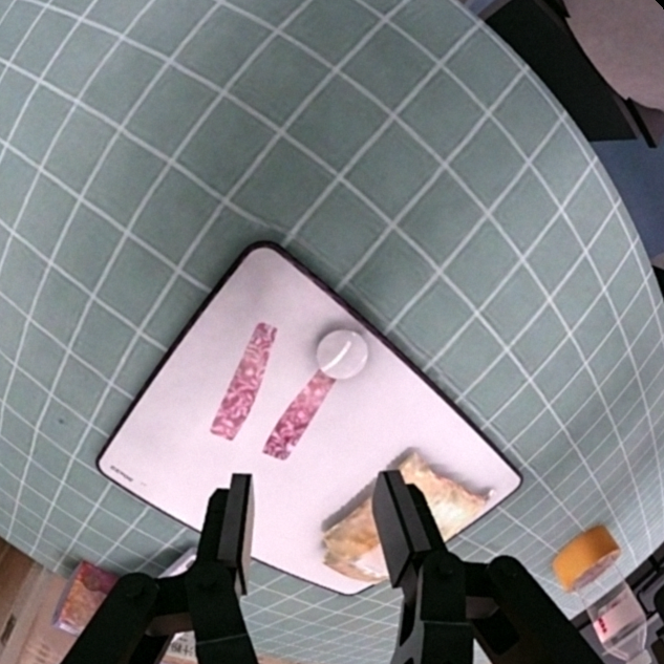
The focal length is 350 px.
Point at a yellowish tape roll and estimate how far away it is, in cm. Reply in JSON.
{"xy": [587, 543], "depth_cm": 28.7}
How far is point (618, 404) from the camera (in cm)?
22.3
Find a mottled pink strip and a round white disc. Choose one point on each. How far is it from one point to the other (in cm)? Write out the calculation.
Mottled pink strip: pixel (262, 346), depth: about 20.2 cm
Round white disc: pixel (348, 349), depth: about 18.9 cm
Gap across the image: about 4.7 cm
Depth gap = 20.2 - 18.9 = 1.3 cm
Straight-line distance = sqrt(gap across the image^2 + depth gap^2) = sqrt(4.7^2 + 1.3^2) = 4.9 cm
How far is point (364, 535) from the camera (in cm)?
23.5
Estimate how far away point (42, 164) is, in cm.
16.4
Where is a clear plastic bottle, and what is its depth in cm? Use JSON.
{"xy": [607, 580], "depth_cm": 23.7}
